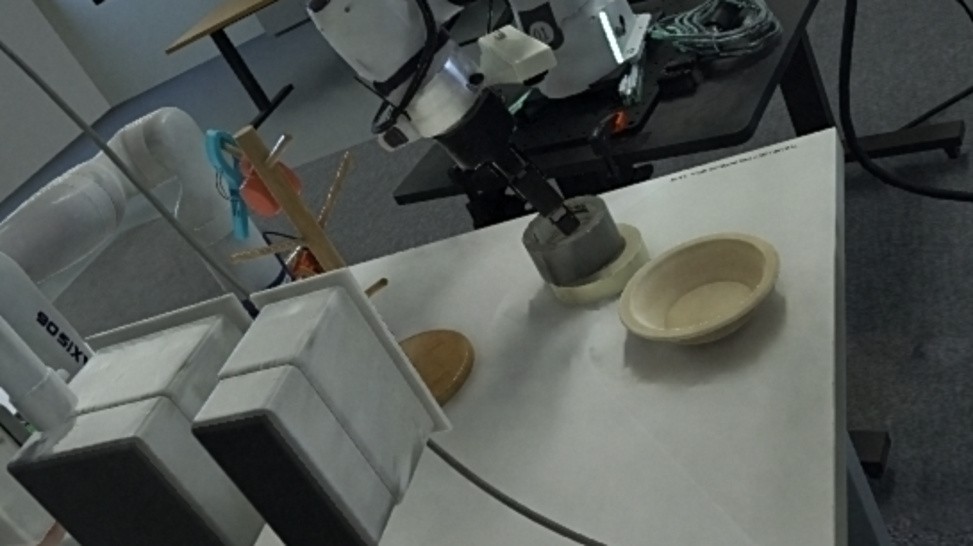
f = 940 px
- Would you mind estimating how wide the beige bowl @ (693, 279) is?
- 15.6 cm
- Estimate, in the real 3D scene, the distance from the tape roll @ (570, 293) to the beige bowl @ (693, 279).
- 14.0 cm
